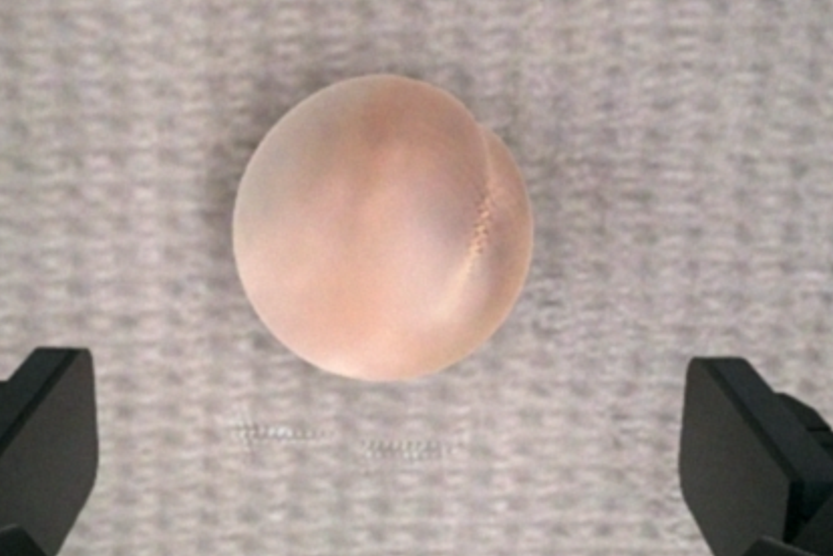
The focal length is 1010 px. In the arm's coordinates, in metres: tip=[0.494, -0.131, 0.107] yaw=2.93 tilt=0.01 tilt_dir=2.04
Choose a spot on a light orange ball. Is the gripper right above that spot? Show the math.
Light orange ball: at (367, 204)
Spot straight below the gripper: (387, 310)
Offset right in the image ≈ -0.003 m
Offset up in the image ≈ 0.021 m
Image right, in the arm's axes = (cos(yaw), sin(yaw)) = (cos(2.93), sin(2.93)) = (-0.978, 0.210)
Image up, in the arm's axes = (-sin(yaw), cos(yaw)) = (-0.210, -0.978)
Move = offset right × image right + offset up × image up = -0.003 × (-0.978, 0.210) + 0.021 × (-0.210, -0.978) = (-0.001, -0.021) m
Goal = tip + move = (0.494, -0.131) + (-0.001, -0.021) = (0.493, -0.152) m
Length of the move = √((-0.001)² + (-0.021)²) = 0.021 m
Lined up (within 0.02 m)? 0.021 ≥ 0.02, so no
